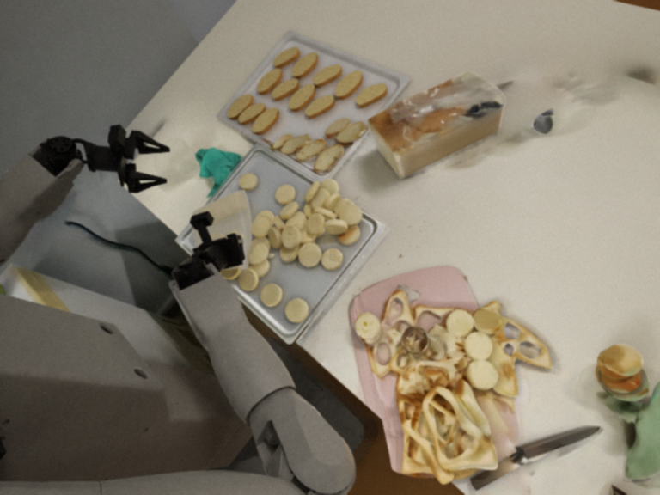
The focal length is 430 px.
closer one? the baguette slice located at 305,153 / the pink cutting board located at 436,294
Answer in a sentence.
In the depth comparison of the baguette slice located at 305,153 and the pink cutting board located at 436,294, the closer one is the pink cutting board.
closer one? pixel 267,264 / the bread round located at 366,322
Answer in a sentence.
In the depth comparison of pixel 267,264 and the bread round located at 366,322, the closer one is the bread round located at 366,322.
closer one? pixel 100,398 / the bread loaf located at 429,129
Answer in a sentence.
In the depth comparison of pixel 100,398 and the bread loaf located at 429,129, the closer one is pixel 100,398.
